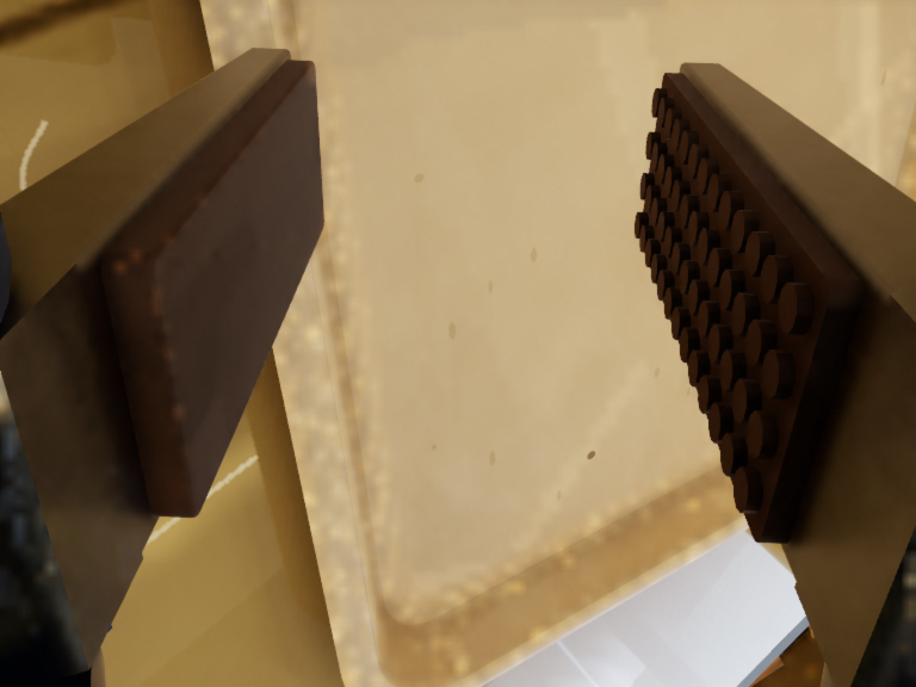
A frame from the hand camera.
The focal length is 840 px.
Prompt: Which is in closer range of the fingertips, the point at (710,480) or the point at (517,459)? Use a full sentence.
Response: Checking the point at (710,480) against the point at (517,459), the one nearer my gripper is the point at (517,459).

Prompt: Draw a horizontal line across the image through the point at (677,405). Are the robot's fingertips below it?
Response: No.

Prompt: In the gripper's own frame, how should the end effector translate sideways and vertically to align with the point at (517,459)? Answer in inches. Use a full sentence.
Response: To line the gripper up with the point at (517,459) in its own frame, it should move 0.4 in right and 4.4 in down.

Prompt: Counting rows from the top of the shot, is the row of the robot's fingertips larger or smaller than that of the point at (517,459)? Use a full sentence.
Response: The row number is smaller for the robot's fingertips.

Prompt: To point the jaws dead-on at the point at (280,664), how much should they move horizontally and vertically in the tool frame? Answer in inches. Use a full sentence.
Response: The alignment correction needed for the point at (280,664) in the end effector's frame is 2.0 in left and 6.0 in down.

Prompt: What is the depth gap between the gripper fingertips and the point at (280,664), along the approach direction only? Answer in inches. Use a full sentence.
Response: Moving straight along its axis, the tool tip reaches the level of the point at (280,664) after 1.9 in.

